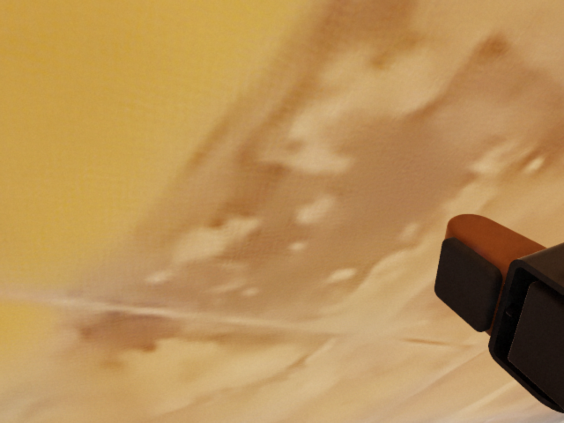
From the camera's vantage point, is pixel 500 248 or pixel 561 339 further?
pixel 500 248

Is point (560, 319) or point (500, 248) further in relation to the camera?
point (500, 248)

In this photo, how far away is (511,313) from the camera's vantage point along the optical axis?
13.4 centimetres

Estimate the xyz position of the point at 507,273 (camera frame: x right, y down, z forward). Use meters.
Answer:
(0.059, 0.016, 0.131)

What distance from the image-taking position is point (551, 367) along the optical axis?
124mm

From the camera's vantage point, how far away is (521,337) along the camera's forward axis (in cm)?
13.0

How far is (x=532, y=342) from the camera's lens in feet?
0.42

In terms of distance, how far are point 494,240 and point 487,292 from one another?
17mm

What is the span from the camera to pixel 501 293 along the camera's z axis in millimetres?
134

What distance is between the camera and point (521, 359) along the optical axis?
132mm

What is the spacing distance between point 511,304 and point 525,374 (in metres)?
0.02

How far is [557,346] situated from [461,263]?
0.03m

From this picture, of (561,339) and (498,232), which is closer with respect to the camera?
(561,339)

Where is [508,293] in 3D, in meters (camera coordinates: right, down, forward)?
(0.060, 0.022, 0.132)

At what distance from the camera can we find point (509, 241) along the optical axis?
14.2 cm

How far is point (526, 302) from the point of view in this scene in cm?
12.6

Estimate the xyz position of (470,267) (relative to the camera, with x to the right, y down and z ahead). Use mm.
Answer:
(53, 16, 139)

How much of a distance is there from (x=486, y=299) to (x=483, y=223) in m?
0.03

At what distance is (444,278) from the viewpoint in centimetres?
15.1
